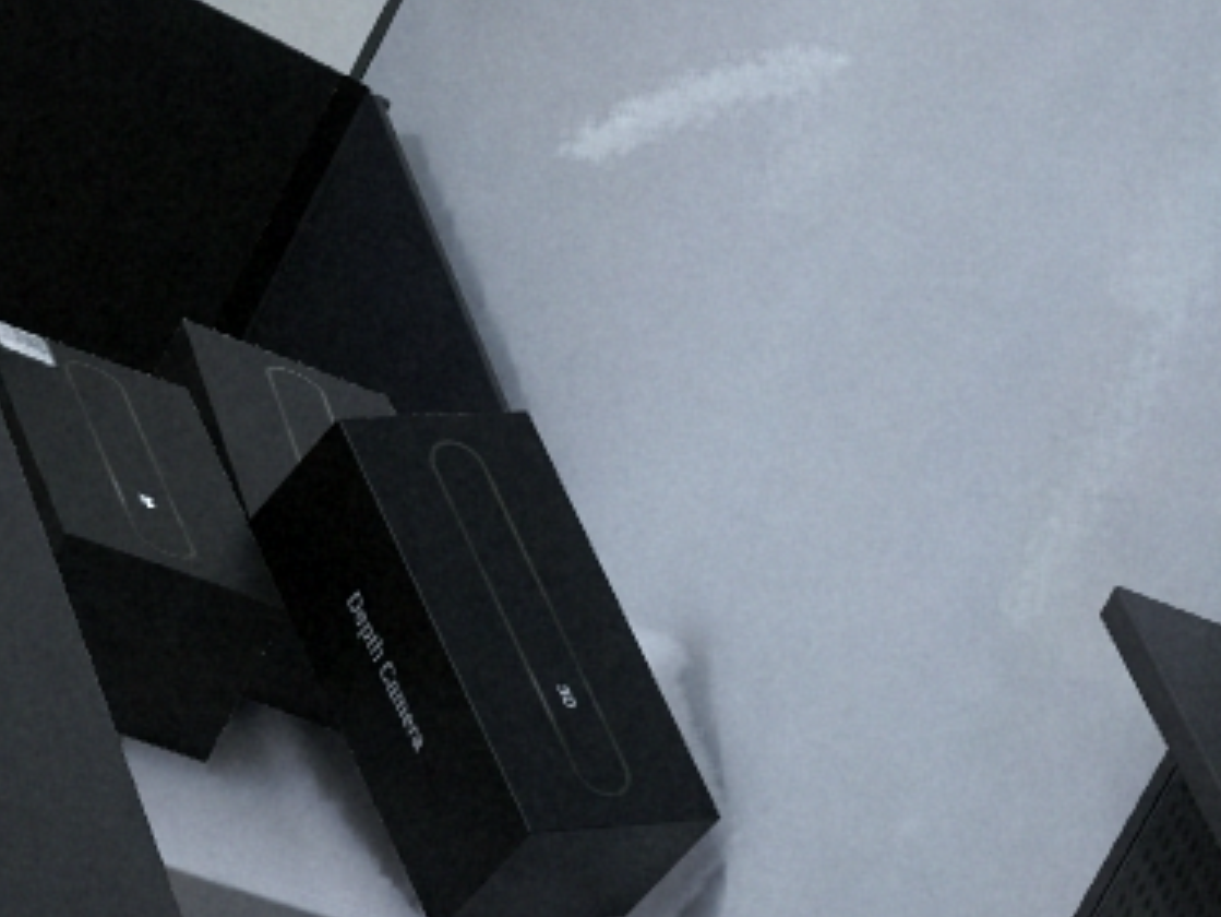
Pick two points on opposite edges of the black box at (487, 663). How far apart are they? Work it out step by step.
Real size: about 12.4 cm
Opposite edges: (340, 731), (618, 604)
Size in the image = sqrt((618 - 340)^2 + (731 - 604)^2) = 306 px
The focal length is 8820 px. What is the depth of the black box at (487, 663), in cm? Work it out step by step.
Depth = focal length * real size / size in the image = 8820 * 12.4 / 306 = 357.4 cm
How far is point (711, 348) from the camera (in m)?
3.744
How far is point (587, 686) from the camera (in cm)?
353.8
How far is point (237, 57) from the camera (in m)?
4.183
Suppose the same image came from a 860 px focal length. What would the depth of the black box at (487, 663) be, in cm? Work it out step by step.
Depth = focal length * real size / size in the image = 860 * 12.4 / 306 = 34.8 cm
